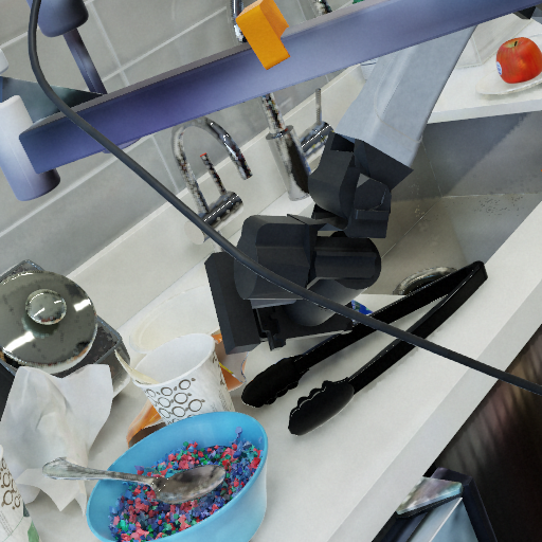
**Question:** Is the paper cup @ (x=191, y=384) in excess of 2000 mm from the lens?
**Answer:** Nope.

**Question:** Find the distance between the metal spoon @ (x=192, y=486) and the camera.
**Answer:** Roughly 871 mm.

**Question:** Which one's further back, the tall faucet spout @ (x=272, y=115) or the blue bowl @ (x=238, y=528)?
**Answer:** The tall faucet spout.

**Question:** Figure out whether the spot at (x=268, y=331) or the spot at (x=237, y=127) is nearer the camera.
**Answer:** The spot at (x=268, y=331).

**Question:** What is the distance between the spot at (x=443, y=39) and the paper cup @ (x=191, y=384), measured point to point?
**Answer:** Roughly 391 mm.

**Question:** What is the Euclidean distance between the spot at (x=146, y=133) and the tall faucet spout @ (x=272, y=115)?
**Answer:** Roughly 974 mm.

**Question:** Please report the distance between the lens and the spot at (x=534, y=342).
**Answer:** Roughly 1072 mm.

